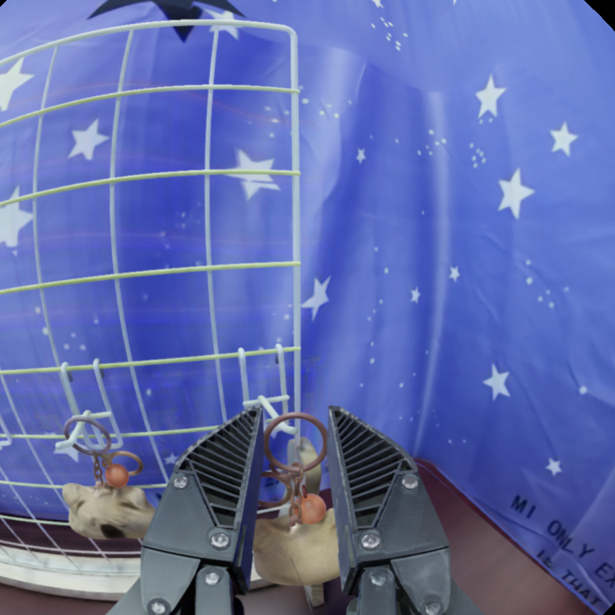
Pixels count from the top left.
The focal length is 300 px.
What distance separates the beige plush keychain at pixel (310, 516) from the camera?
4.3 in
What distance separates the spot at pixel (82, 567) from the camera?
6.2 in
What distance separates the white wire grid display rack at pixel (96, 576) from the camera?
6.1 in
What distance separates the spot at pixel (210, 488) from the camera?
2.8 in
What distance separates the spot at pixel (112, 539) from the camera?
9.1 in
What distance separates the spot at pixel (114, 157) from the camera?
4.5 in
